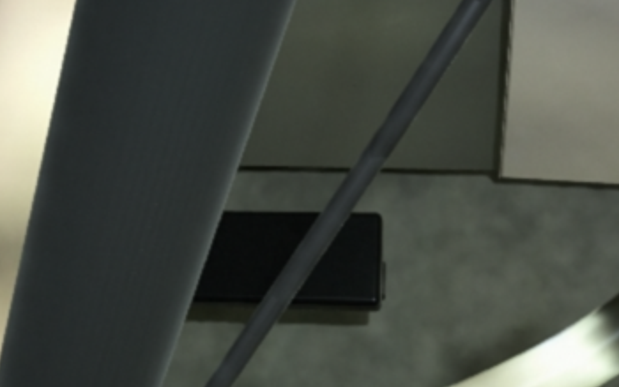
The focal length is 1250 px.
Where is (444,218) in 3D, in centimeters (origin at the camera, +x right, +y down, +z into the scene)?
(12.9, 2.3, 120.6)

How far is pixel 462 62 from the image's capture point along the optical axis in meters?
0.97

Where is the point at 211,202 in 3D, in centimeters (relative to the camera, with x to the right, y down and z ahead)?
(-1.5, 0.1, 18.8)

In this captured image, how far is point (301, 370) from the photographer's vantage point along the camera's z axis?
1172 millimetres

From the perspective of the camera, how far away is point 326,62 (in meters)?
0.98

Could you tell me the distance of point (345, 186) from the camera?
0.807 ft

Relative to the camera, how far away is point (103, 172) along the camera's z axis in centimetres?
17.8

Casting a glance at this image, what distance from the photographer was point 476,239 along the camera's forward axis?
1196mm

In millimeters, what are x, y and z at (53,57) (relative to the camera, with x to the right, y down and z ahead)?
(-80, -43, 385)

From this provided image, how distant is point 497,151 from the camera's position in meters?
1.14

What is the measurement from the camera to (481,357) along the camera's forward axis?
1.16 metres

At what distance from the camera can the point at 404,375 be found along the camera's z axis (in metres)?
1.16
